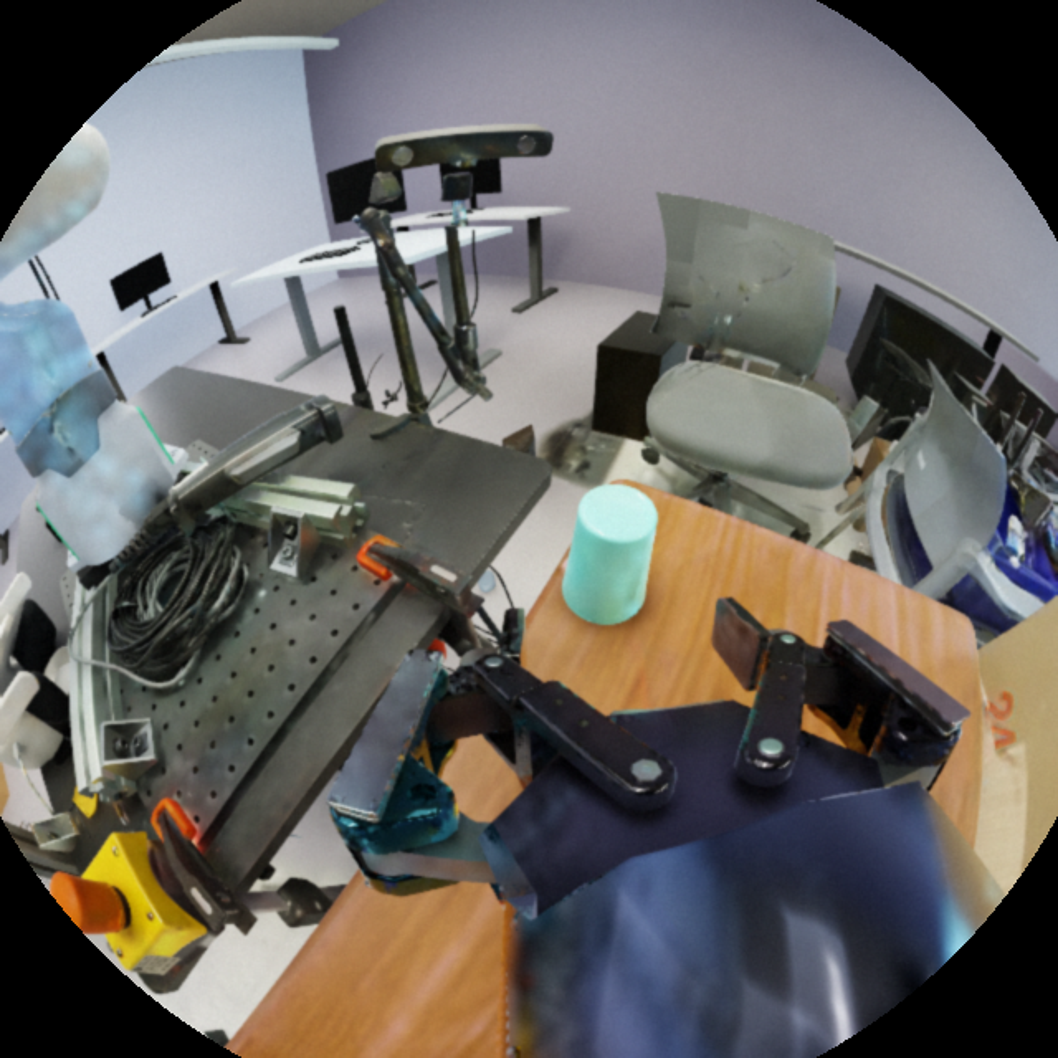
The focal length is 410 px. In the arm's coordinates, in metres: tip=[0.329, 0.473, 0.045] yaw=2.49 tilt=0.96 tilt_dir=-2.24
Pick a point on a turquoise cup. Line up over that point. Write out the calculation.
Turquoise cup: pixel (615, 551)
Going straight down, the gripper lands at: (602, 670)
Gap right in the picture ≈ 0.002 m
Gap up in the picture ≈ 0.033 m
Picture right, in the arm's axes = (cos(yaw), sin(yaw)) = (cos(2.49), sin(2.49)) = (-0.795, 0.606)
Picture up, in the arm's axes = (-sin(yaw), cos(yaw)) = (-0.606, -0.795)
Move = gap right × picture right + gap up × picture up = 0.002 × (-0.795, 0.606) + 0.033 × (-0.606, -0.795) = (-0.022, -0.025) m
Target = tip + move = (0.329, 0.473) + (-0.022, -0.025) = (0.307, 0.448) m
Length of the move = √((-0.022)² + (-0.025)²) = 0.033 m
Already lined up (within 0.02 m)? 0.033 ≥ 0.02, so no
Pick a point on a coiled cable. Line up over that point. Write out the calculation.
Coiled cable: pixel (159, 579)
Going straight down, the gripper lands at: (602, 670)
Gap right in the picture ≈ -0.374 m
Gap up in the picture ≈ 0.063 m
Picture right, in the arm's axes = (cos(yaw), sin(yaw)) = (cos(2.49), sin(2.49)) = (-0.795, 0.606)
Picture up, in the arm's axes = (-sin(yaw), cos(yaw)) = (-0.606, -0.795)
Move = gap right × picture right + gap up × picture up = -0.374 × (-0.795, 0.606) + 0.063 × (-0.606, -0.795) = (0.259, -0.277) m
Target = tip + move = (0.329, 0.473) + (0.259, -0.277) = (0.588, 0.196) m
Length of the move = √(0.259² + (-0.277)²) = 0.379 m
Already lined up (within 0.02 m)? 0.379 ≥ 0.02, so no
